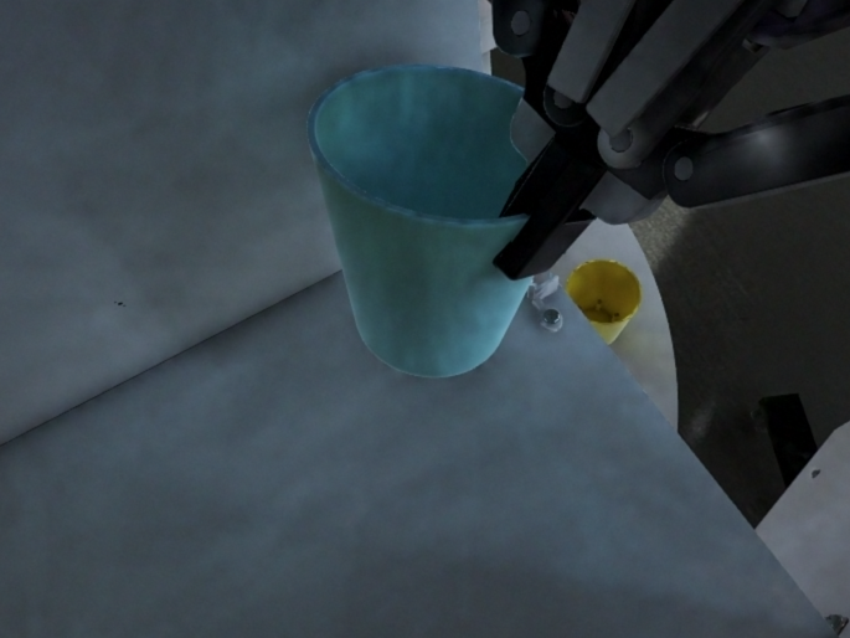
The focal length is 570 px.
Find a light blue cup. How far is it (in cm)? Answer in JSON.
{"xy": [429, 288], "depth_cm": 15.8}
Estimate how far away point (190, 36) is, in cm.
15.9
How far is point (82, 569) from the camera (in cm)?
22.1
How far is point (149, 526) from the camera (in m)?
0.227
